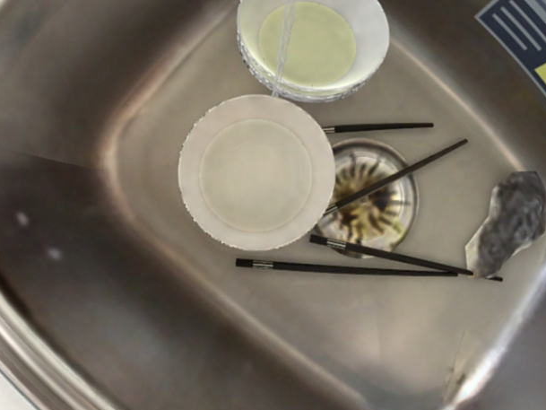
How far does the dark chopstick near (333, 270) lie from the point of view of this shot? Round it.
0.32 metres
Estimate the distance between the camera and the dark grey crumpled scrap near (510, 200). Round it.
0.31 metres
What's the camera's distance to the white bowl near (258, 160)? Round it.
0.29 metres
What's the distance from my viewpoint to point (203, 143)? Round it.
0.28 metres
